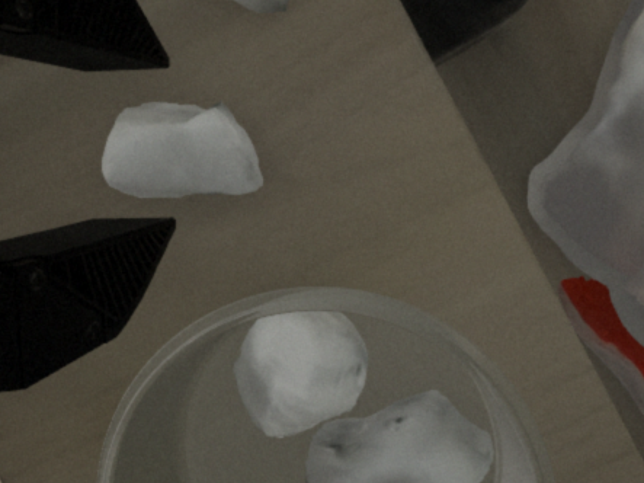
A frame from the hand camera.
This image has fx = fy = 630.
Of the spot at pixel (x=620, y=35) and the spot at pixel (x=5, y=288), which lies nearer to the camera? spot at pixel (x=5, y=288)
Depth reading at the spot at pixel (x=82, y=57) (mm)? 165
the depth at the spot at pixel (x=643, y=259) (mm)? 435
